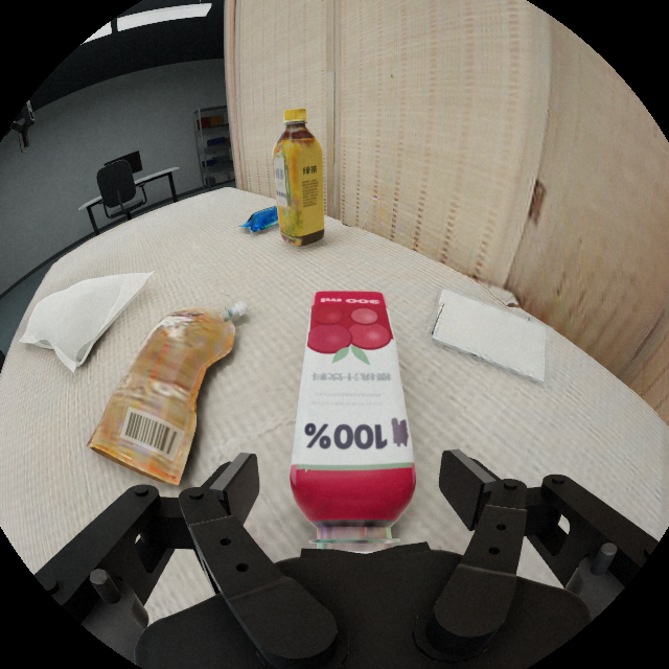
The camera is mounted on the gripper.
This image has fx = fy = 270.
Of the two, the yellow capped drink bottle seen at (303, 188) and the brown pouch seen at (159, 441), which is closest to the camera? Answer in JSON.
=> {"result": "brown pouch"}
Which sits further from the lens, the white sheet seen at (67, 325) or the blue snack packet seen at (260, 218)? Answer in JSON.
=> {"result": "blue snack packet"}
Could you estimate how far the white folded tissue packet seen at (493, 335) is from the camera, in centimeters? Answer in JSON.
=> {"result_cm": 23.5}
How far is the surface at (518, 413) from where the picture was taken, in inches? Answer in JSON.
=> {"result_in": 6.9}
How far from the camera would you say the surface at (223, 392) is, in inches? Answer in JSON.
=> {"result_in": 7.8}
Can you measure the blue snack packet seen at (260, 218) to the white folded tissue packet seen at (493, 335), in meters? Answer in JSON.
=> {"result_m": 0.409}
